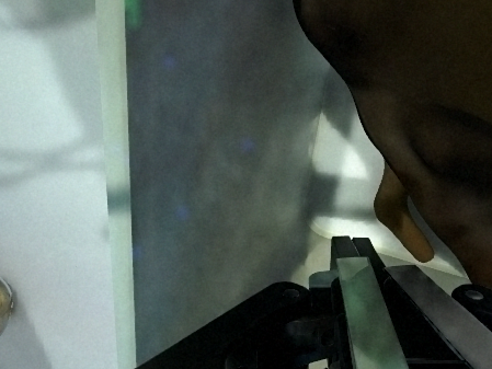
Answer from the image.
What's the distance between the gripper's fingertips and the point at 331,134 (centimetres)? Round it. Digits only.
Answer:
10
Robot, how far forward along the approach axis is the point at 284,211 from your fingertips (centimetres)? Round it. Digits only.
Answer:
7
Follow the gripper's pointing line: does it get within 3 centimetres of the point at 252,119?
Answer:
no
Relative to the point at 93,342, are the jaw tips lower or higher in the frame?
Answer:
higher
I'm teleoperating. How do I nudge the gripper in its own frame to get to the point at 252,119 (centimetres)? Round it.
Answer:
left 4, up 5, forward 1
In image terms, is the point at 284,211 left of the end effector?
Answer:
yes
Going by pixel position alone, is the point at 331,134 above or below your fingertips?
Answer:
above
